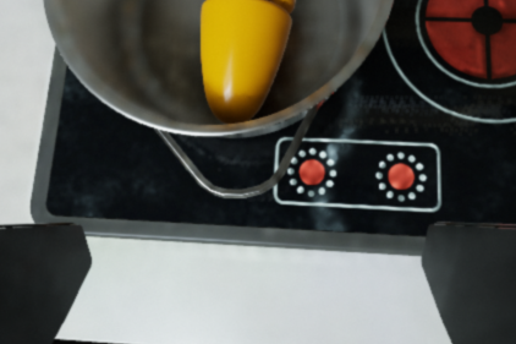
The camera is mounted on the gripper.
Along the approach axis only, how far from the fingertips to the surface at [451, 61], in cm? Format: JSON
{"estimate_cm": 10.6}

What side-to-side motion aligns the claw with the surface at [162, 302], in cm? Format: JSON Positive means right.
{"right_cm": -4.4}

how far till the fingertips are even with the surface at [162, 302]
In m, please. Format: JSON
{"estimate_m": 0.049}

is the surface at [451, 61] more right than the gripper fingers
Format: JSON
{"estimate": true}

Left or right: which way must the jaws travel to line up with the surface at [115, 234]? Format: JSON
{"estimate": "left"}

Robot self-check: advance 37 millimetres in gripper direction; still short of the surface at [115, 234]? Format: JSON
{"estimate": true}

